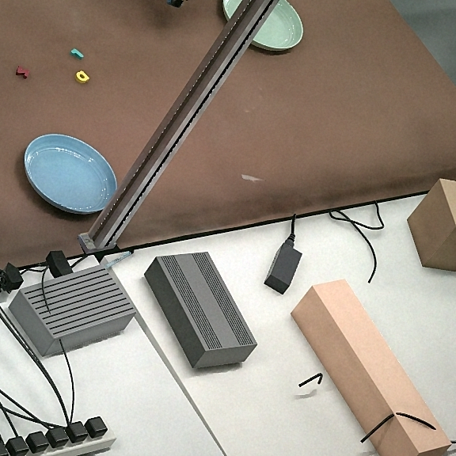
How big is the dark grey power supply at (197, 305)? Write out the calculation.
Physical size ~ 23.7 cm
Edges: (172, 255), (228, 363)
Size in pixels = sqrt((228 - 172)**2 + (363 - 255)**2) = 122 px
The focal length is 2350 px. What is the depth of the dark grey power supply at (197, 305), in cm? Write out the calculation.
Distance from the camera = focal length * physical size / size in pixels = 2350 * 23.7 / 122 = 456.5 cm
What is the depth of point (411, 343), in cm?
477.0
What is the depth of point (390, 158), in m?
5.12
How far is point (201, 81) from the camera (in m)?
4.22
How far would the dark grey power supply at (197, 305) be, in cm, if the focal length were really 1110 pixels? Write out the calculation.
Distance from the camera = focal length * physical size / size in pixels = 1110 * 23.7 / 122 = 215.6 cm
